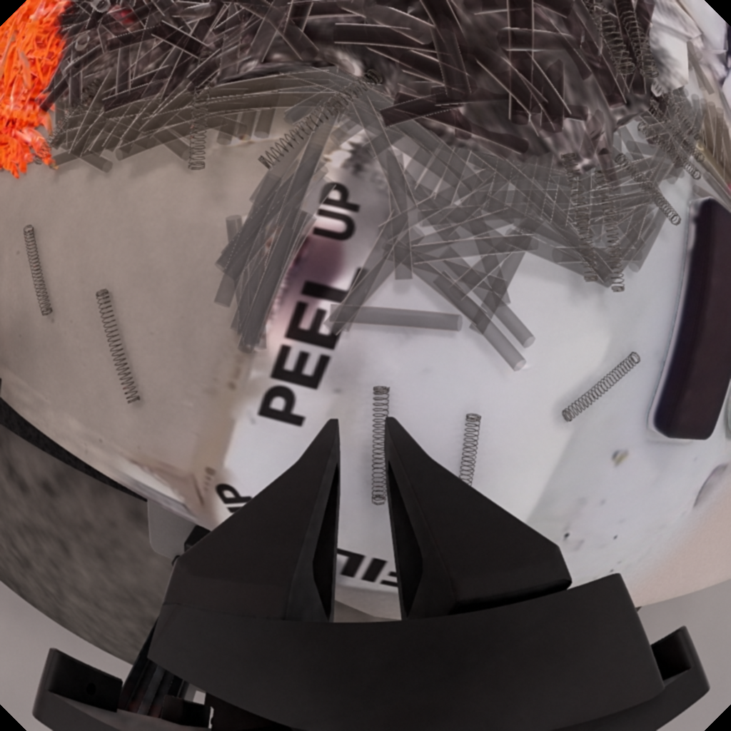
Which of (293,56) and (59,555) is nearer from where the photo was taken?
(293,56)

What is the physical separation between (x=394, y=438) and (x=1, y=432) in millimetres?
1785

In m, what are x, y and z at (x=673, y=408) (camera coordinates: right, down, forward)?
(0.177, 0.025, 0.140)

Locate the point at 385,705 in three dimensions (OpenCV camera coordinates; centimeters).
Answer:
(0.2, 4.1, 2.7)

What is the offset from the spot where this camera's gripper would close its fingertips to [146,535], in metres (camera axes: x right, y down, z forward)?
(-0.790, 0.593, 0.845)

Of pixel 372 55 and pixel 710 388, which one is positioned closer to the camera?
pixel 372 55

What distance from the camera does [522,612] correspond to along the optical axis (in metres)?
0.034

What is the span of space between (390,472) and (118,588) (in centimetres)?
172.4

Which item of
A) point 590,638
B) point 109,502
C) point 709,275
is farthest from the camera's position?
point 109,502

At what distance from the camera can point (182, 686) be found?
0.323m

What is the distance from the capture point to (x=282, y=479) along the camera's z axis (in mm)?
69

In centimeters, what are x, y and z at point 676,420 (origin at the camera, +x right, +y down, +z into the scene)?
(18.3, 3.2, 14.1)

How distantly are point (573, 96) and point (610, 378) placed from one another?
0.460ft

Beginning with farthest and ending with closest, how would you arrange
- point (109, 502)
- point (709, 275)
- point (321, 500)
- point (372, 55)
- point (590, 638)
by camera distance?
point (109, 502), point (709, 275), point (372, 55), point (321, 500), point (590, 638)

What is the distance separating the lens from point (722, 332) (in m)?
0.133

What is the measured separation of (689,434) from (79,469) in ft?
4.905

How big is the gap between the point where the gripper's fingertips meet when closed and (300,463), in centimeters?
4.1

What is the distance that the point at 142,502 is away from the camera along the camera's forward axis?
0.934 meters

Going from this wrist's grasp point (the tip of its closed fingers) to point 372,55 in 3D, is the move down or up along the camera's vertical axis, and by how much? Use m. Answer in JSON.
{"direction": "up", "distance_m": 0.142}

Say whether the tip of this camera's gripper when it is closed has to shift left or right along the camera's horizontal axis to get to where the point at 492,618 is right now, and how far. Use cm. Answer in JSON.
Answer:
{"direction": "right", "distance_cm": 1.8}

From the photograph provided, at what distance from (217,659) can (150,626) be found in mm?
1878

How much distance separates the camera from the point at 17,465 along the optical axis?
2.937 ft

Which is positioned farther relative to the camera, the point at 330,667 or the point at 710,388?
the point at 710,388

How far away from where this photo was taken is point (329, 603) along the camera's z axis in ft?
0.256

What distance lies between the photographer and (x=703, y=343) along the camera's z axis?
13.4 cm

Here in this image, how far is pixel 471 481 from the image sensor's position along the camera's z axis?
0.504ft

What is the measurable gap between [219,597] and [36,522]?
6.240ft
